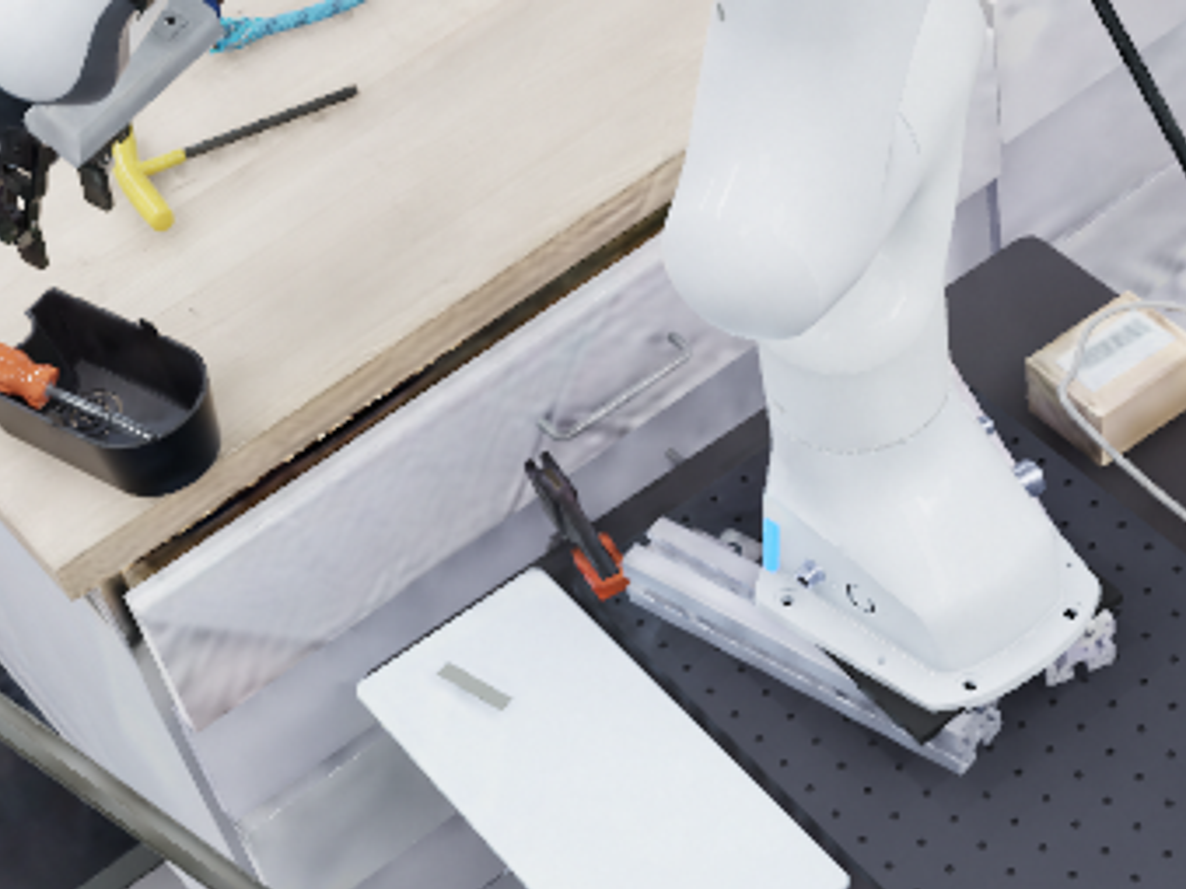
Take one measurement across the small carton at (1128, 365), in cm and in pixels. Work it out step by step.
Actual span ≈ 8.2 cm
Endpoints: (1092, 329), (1178, 416)
Span in the image = √((1178 − 1092)² + (416 − 329)²) = 122 px
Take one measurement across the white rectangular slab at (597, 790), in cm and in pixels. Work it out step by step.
Actual span ≈ 15.4 cm
Endpoints: (510, 868), (685, 713)
Span in the image = √((685 − 510)² + (868 − 713)²) = 234 px
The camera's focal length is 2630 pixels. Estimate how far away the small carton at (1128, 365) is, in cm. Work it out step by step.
Distance from the camera = focal length × actual span / span in the image = 2630 × 8.2 / 122 = 176.8 cm
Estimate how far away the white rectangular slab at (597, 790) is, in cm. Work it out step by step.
Distance from the camera = focal length × actual span / span in the image = 2630 × 15.4 / 234 = 173.1 cm
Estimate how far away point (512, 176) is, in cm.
185.2
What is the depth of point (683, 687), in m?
1.70
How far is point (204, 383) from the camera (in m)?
1.70
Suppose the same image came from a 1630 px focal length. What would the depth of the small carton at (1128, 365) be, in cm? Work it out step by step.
Distance from the camera = focal length × actual span / span in the image = 1630 × 8.2 / 122 = 109.6 cm
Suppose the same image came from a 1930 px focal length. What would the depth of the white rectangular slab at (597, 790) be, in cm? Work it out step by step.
Distance from the camera = focal length × actual span / span in the image = 1930 × 15.4 / 234 = 127.0 cm
